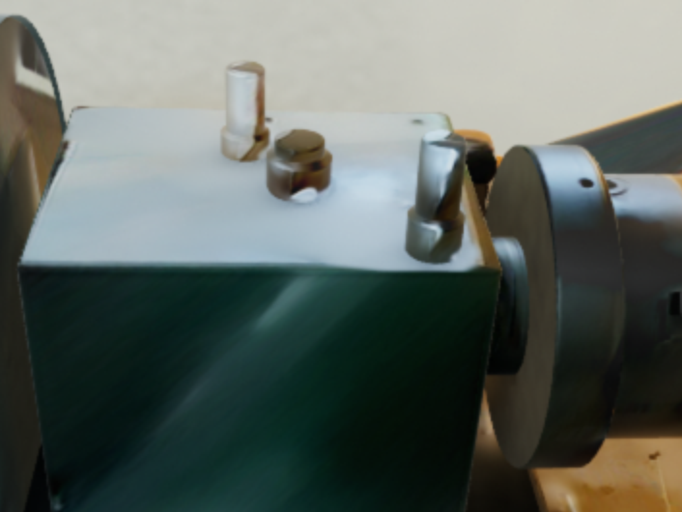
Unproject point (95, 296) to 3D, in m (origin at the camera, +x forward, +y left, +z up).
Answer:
(0.512, 0.117, -0.019)

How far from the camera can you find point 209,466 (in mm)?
575

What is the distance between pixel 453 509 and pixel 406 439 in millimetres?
62

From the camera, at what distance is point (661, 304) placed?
1.879 feet

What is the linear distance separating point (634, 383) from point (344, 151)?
210 mm

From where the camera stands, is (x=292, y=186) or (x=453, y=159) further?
(x=292, y=186)

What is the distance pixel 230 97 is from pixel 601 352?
9.55 inches

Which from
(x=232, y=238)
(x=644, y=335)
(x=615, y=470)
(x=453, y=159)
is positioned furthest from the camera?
(x=615, y=470)

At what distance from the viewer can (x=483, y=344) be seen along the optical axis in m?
0.543

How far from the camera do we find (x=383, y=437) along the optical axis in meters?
0.572

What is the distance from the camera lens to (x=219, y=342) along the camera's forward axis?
531 mm

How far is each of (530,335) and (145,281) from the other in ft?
0.735

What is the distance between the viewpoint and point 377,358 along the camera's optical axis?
54.3 centimetres

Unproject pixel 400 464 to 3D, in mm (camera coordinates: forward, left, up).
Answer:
(584, -33, -114)

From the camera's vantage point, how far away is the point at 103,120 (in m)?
0.642

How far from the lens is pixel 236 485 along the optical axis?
0.584 metres

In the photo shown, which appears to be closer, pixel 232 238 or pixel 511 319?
pixel 232 238
